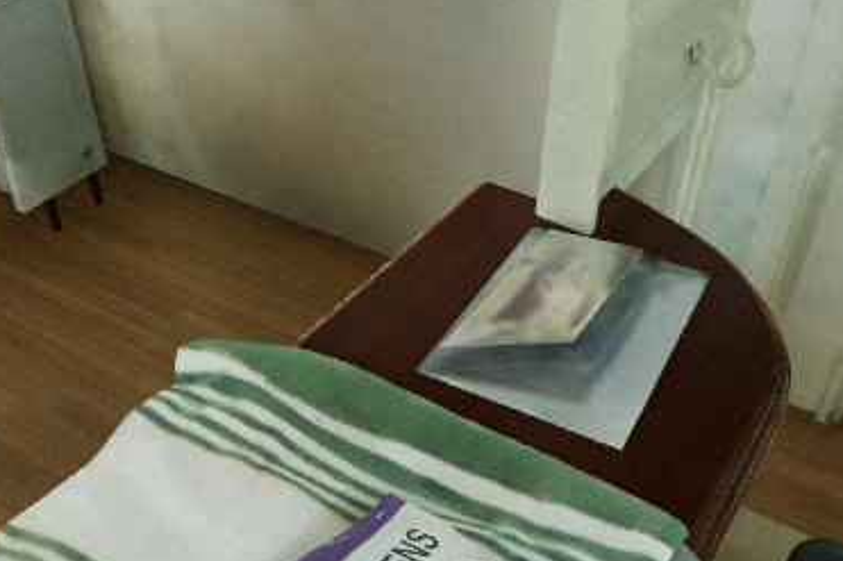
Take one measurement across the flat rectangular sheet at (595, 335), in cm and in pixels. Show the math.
True size ~ 12.7 cm
Endpoints: (479, 290), (665, 362)
Size in the image = sqrt((665 - 479)**2 + (362 - 290)**2) = 199 px
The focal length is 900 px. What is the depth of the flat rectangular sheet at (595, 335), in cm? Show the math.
Distance = focal length * true size / size in the image = 900 * 12.7 / 199 = 57.4 cm
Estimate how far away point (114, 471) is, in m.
0.463
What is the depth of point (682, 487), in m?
0.467
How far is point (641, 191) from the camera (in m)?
0.789
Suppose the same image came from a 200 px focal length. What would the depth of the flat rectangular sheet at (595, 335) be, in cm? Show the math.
Distance = focal length * true size / size in the image = 200 * 12.7 / 199 = 12.8 cm
